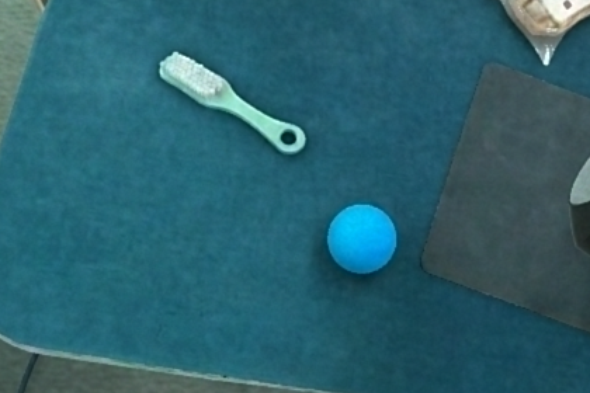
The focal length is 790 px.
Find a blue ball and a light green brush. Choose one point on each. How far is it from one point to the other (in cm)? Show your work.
Blue ball: at (357, 226), depth ≈ 71.3 cm
Light green brush: at (195, 80), depth ≈ 77.5 cm
Offset in the image plane ≈ 21.3 cm
Depth offset = 77.5 − 71.3 = 6.2 cm
Straight-line distance = √(offset in the image plane² + depth offset²) = √(21.3² + 6.2²) = 22.2 cm
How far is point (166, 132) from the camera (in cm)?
77.6
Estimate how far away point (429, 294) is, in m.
0.769
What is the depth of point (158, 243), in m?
0.743
